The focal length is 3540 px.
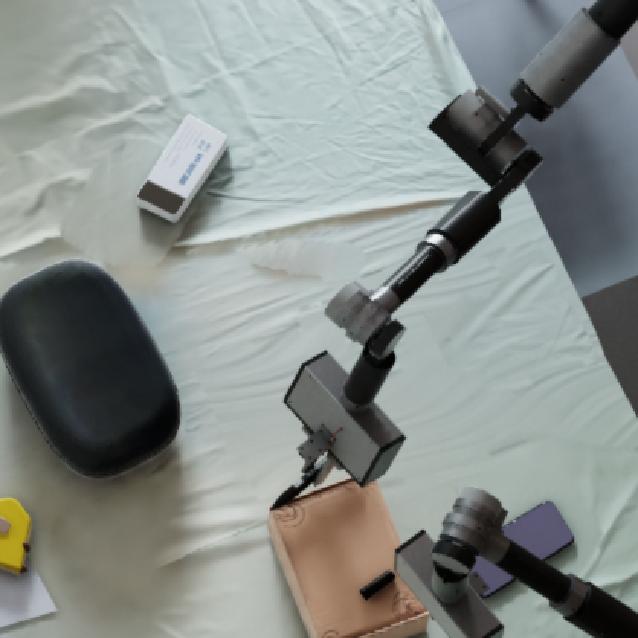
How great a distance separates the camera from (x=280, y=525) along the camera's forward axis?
4493mm

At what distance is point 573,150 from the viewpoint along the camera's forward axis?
559.1 centimetres

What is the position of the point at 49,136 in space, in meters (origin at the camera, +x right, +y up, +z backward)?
(-0.364, 0.247, -4.790)

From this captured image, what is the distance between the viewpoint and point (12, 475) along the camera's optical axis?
15.189 ft

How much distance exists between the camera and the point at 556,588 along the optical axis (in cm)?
408.0

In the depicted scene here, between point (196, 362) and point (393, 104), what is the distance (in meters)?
0.455

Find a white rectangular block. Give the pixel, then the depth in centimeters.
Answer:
(182, 154), 475.5 centimeters

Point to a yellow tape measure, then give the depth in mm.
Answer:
(6, 516), 4580 mm

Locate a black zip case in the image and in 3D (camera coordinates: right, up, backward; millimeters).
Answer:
(84, 402), at (-302, -107, -4556)

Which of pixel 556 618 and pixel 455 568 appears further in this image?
pixel 556 618

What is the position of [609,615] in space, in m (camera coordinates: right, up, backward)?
(0.337, -0.344, -4.097)

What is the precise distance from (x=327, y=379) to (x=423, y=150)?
0.532 m

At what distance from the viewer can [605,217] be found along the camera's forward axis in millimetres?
5552

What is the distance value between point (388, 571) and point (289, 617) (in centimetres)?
17.5

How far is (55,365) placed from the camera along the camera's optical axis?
457.3 centimetres

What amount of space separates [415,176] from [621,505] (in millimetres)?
535

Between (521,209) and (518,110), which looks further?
(521,209)

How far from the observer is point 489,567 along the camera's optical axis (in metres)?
4.580

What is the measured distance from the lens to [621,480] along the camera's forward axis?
463.0 centimetres

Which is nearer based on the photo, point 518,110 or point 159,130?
point 518,110
